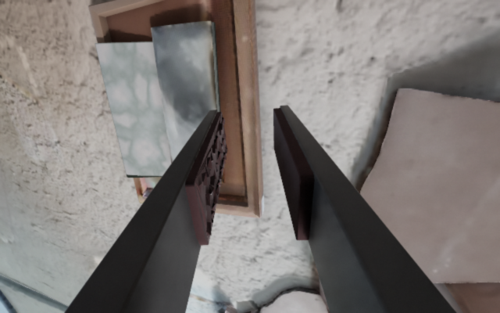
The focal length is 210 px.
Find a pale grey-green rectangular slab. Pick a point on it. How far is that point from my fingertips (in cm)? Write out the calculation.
Where the fingertips would meet: at (250, 130), depth: about 9.7 cm
Pale grey-green rectangular slab: at (130, 81), depth: about 17.7 cm
Forward = object depth - fingertip depth = 17.7 - 9.7 = 8.0 cm
Right of the fingertips: about -10.0 cm
Down from the fingertips: about -5.0 cm
Straight-line distance = sqrt(forward^2 + right^2 + down^2) = sqrt(8.0^2 + (-10.0)^2 + (-5.0)^2) = 13.7 cm
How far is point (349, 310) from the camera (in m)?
0.030
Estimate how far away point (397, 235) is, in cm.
15.3
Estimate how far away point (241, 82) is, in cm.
15.4
